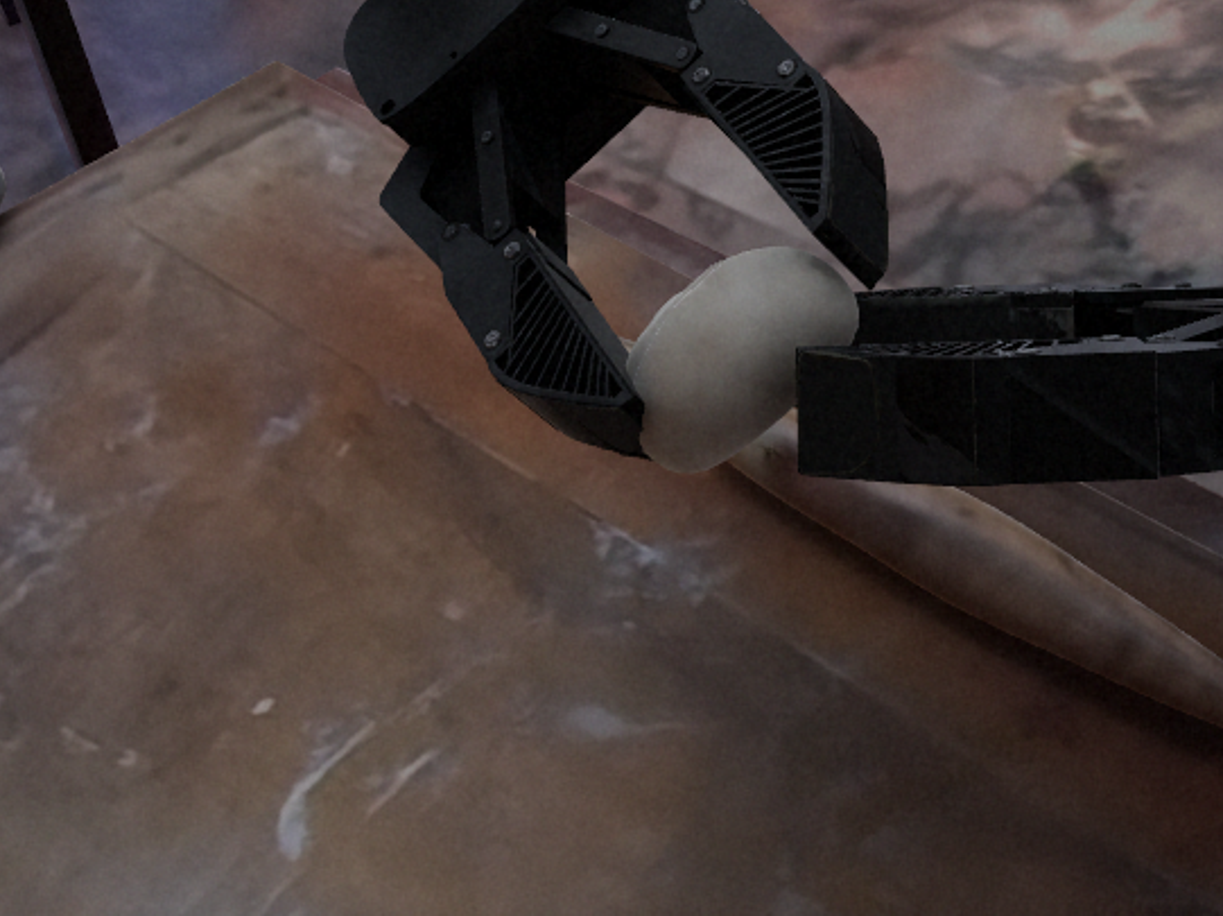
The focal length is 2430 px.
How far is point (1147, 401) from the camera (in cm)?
47.2
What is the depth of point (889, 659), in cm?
74.5
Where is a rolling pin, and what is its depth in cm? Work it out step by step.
Pixel: (1018, 571)
Opposite edges: (1001, 630), (1053, 544)
Size in the image = √((1053 - 1001)² + (630 - 544)²) = 100 px
Real size ≈ 3.0 cm
Distance from the camera = focal length × real size / size in the image = 2430 × 3.0 / 100 = 72.9 cm
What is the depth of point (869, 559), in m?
0.78
